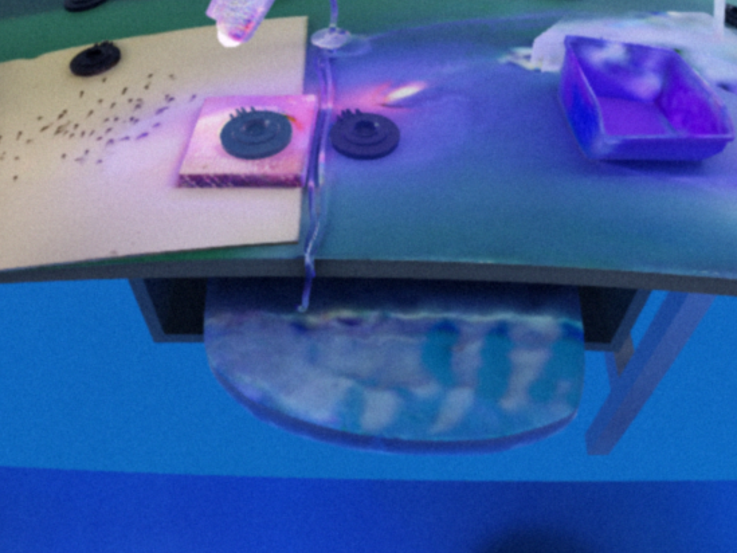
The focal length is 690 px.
depth of the purple box seen at (600, 85)
A: 581mm B: 1039mm C: 324mm D: 181mm
A

Tell me how far into the scene the pink block seen at (301, 110) sits, measured from the camera.
A: 339mm B: 539mm C: 213mm D: 858mm
B

Along the viewing direction, how far away is the spot at (643, 65)?
A: 265mm B: 563mm C: 125mm D: 1195mm
B

Do you think the spot at (334, 18) or the spot at (36, 266) is closer to the camera?
A: the spot at (36, 266) B: the spot at (334, 18)
A

What distance is the spot at (659, 112) from the camera at?
A: 583mm B: 1139mm
A

Of the spot at (718, 34) and the spot at (453, 423), which is a longer way from the camera?
A: the spot at (453, 423) B: the spot at (718, 34)
B

